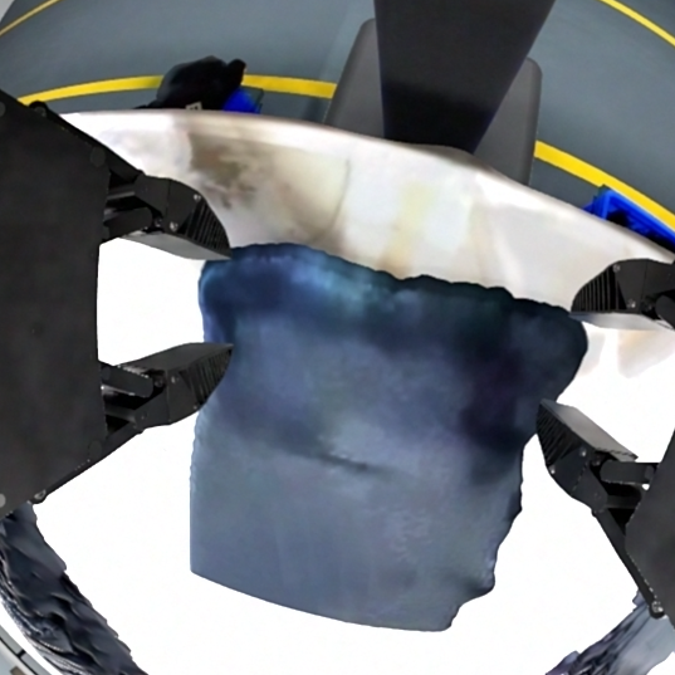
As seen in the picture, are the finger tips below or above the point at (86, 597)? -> above
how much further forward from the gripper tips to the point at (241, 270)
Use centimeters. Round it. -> approx. 2 centimeters
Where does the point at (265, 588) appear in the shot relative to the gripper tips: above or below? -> below
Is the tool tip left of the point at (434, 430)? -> yep
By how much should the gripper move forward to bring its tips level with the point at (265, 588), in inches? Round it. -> approx. 1 inch
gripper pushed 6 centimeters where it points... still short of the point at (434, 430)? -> nope
